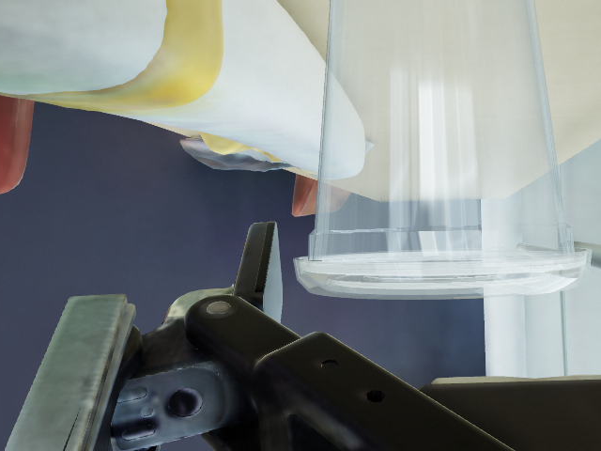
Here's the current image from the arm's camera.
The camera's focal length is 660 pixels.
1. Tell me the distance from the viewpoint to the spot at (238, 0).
0.200 m from the camera.
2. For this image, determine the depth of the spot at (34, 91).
0.150 m or so.
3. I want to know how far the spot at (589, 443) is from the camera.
Maybe 0.084 m.
